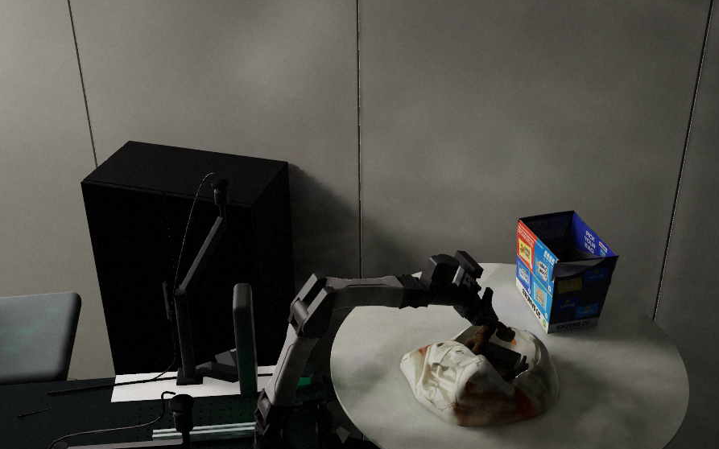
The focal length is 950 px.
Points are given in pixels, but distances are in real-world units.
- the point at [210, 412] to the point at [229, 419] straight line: 0.06 m
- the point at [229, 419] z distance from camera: 2.39 m
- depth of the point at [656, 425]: 2.26 m
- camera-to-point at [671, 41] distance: 2.62 m
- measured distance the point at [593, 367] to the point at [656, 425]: 0.24 m
